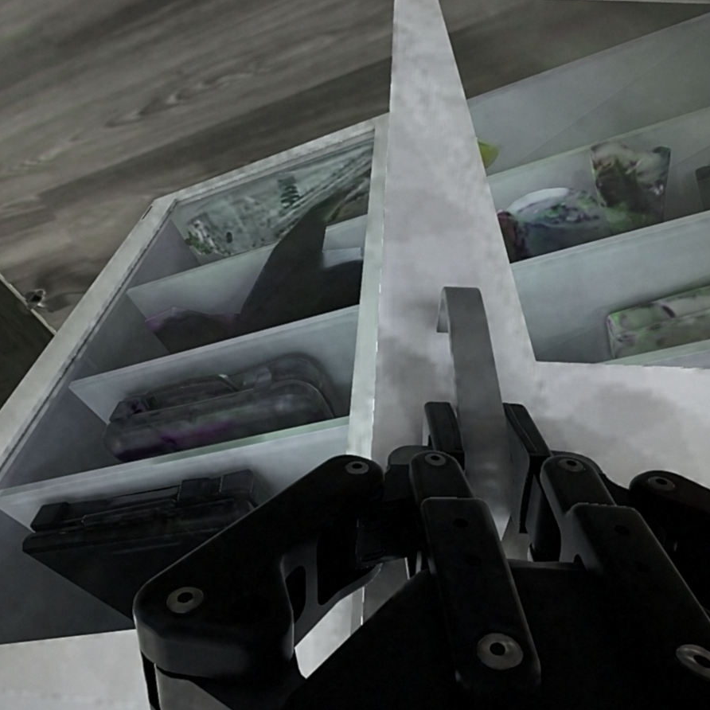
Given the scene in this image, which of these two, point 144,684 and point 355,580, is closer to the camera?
point 355,580

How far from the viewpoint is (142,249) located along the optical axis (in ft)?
3.433

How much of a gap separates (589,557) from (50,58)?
4.866 ft

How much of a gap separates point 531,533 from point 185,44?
1.315m

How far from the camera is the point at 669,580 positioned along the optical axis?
8.1 centimetres

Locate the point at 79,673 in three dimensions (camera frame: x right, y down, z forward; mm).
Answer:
(-209, 243, 405)

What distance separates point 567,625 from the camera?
0.080 metres

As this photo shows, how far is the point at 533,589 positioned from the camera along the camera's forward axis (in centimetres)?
8.6

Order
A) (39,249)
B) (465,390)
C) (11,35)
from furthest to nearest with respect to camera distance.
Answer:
(39,249), (11,35), (465,390)

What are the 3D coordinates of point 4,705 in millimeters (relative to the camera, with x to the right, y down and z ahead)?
(-268, 269, 408)

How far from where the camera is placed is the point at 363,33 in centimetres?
112.5

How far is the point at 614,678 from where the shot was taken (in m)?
0.071

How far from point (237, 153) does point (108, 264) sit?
0.456 meters

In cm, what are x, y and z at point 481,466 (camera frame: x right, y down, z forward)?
(3.4, 3.0, 14.0)

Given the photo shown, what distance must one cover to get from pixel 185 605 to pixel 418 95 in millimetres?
459

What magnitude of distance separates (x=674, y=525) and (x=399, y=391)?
0.333ft

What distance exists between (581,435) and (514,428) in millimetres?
48

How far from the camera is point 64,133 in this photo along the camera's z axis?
131.0cm

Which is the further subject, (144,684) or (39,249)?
(39,249)

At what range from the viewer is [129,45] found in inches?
46.18

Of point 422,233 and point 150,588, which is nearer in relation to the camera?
point 150,588

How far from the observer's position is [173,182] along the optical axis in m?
1.375

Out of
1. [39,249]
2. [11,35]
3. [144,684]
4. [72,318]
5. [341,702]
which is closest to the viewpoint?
[341,702]
